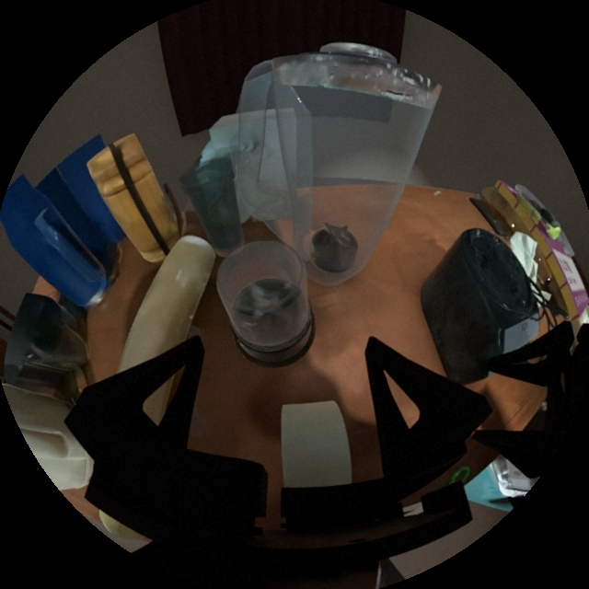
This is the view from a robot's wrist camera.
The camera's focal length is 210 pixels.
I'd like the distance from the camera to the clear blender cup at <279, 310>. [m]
0.142
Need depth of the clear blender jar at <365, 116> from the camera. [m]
0.094
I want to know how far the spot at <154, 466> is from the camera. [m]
0.032
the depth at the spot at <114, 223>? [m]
0.305
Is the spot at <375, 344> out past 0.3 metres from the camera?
Nope
